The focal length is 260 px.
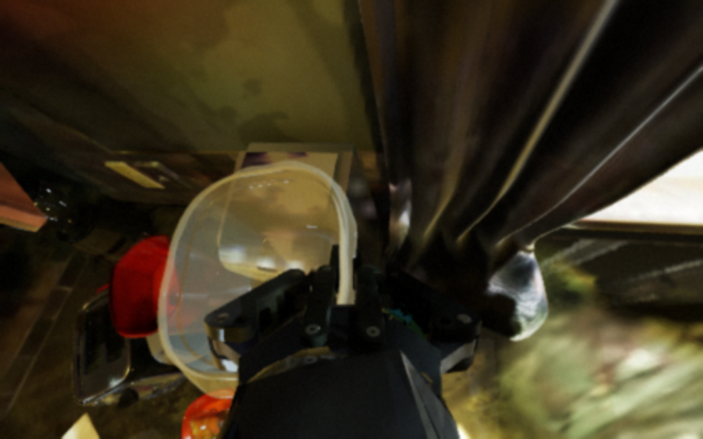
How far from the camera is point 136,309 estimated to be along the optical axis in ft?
1.730

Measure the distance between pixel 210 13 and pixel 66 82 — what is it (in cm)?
33.5

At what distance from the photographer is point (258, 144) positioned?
422 millimetres

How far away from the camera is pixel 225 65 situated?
1.090 ft

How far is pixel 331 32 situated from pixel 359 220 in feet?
0.845

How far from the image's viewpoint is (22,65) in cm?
39.3

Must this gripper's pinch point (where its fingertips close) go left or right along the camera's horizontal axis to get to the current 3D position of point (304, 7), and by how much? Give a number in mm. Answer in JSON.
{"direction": "left", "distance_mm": 42}

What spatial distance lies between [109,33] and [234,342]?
422 mm

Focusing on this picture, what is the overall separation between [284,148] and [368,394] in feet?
1.276

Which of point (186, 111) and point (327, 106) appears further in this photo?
point (186, 111)

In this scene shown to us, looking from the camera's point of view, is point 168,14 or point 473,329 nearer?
point 473,329

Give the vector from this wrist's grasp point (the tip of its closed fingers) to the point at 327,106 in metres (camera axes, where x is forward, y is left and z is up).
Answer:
(0.159, 0.030, 0.191)

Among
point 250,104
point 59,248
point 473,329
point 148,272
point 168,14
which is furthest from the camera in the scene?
point 59,248

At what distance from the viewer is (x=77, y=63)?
14.64 inches

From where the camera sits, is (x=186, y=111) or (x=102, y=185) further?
(x=102, y=185)

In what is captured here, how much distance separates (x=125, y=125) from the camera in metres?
0.500

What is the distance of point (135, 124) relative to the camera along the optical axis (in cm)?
49.1

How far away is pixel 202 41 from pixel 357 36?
0.186m

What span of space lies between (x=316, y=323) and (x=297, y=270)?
2.14 inches

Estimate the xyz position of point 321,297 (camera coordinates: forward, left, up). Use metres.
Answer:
(0.130, 0.015, -0.039)

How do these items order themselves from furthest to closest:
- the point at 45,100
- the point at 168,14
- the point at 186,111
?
the point at 45,100
the point at 186,111
the point at 168,14

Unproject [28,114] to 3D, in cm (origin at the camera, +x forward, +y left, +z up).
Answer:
(51.0, 63.3, 20.5)

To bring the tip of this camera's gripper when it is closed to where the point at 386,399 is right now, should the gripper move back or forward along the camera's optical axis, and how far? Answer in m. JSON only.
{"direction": "back", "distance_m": 0.145}

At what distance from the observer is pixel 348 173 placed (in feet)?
1.182

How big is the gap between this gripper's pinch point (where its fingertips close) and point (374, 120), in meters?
0.246

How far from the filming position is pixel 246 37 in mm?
293

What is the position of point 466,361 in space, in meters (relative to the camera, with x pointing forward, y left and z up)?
(0.123, -0.054, -0.067)
